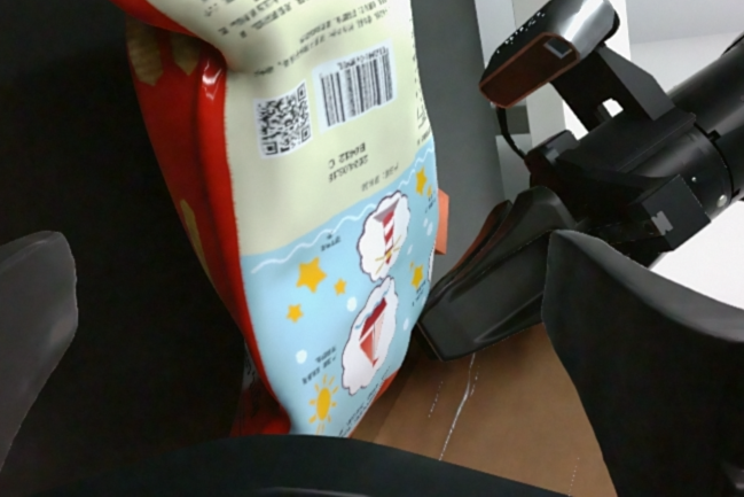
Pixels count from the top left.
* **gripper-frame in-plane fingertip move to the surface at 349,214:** right: 1.1 cm and down: 1.2 cm
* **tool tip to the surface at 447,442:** 17.0 cm
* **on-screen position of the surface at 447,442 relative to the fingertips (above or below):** below
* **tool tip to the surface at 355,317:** 7.1 cm
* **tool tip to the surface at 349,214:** 6.2 cm
